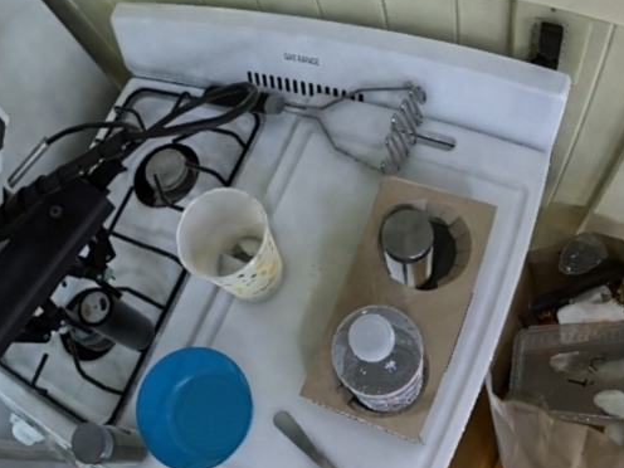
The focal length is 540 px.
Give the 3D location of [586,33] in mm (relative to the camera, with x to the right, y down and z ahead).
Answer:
(284, -201, 481)

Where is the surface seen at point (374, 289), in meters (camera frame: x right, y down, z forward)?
(0.053, 0.047, 0.457)

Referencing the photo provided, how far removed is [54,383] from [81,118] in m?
0.407

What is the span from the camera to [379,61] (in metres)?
0.584

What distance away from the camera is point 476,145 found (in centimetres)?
57.8

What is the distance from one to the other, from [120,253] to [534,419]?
0.576 meters

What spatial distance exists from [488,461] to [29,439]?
3.671 feet

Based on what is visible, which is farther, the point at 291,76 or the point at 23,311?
the point at 291,76

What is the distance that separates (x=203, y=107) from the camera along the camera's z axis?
74.1 centimetres

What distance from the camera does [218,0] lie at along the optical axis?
0.663 m

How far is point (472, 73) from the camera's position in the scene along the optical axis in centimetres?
54.4

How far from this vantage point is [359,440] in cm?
48.5

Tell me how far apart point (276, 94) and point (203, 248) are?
0.261m

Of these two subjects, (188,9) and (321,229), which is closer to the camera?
(321,229)

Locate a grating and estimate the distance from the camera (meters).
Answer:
(160,321), 0.616 meters

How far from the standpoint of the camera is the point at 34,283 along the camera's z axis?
28.3 cm

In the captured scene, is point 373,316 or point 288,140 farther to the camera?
point 288,140

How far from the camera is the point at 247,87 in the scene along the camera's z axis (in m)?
0.311
